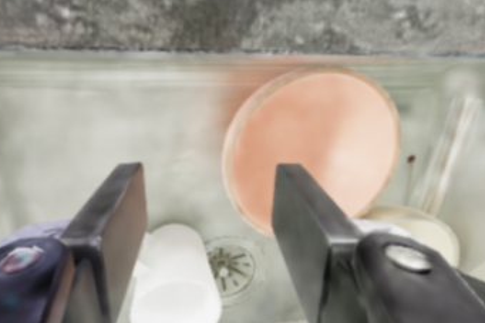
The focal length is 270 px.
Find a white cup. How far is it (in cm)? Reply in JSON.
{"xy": [187, 312], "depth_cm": 27.8}
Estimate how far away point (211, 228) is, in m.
0.328
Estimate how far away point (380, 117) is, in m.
0.236
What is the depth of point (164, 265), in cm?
24.3
